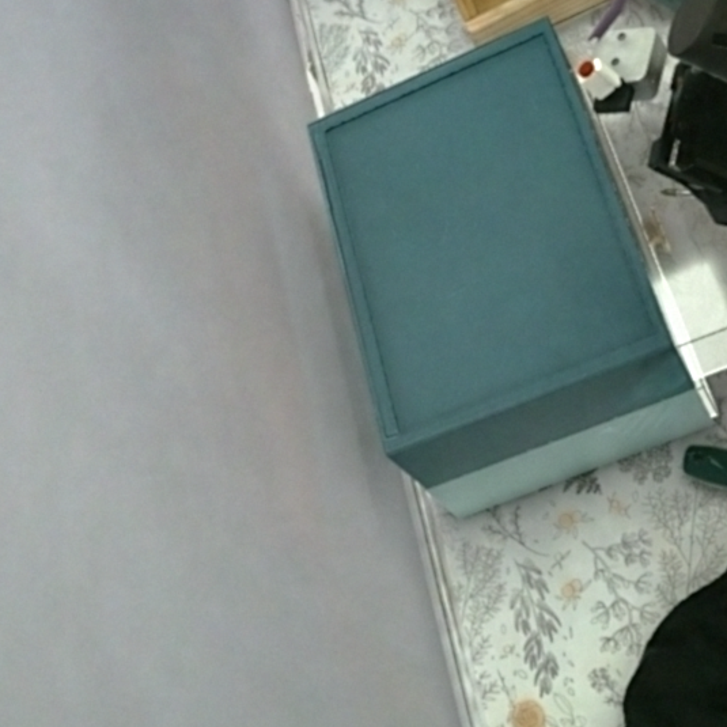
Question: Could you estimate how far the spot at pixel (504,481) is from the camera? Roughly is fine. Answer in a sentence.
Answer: The depth at the spot at pixel (504,481) is 1.08 m.

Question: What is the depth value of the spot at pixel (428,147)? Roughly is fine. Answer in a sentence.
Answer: In this image, the depth of the spot at pixel (428,147) is roughly 1.09 m.

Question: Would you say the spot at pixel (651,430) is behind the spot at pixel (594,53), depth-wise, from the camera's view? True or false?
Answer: true

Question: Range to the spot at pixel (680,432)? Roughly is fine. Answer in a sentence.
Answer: The distance between the camera and the spot at pixel (680,432) comes out to 1.06 m.

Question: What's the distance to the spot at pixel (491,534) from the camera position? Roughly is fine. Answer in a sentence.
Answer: In this image, the depth of the spot at pixel (491,534) is roughly 1.11 m.

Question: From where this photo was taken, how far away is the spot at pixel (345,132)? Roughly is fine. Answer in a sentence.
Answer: Along the camera's viewing axis, the spot at pixel (345,132) is 1.13 m out.

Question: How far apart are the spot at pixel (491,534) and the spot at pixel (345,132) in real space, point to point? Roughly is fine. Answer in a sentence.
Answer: In the real scene, the spot at pixel (491,534) and the spot at pixel (345,132) are separated by 0.37 m, point to point.

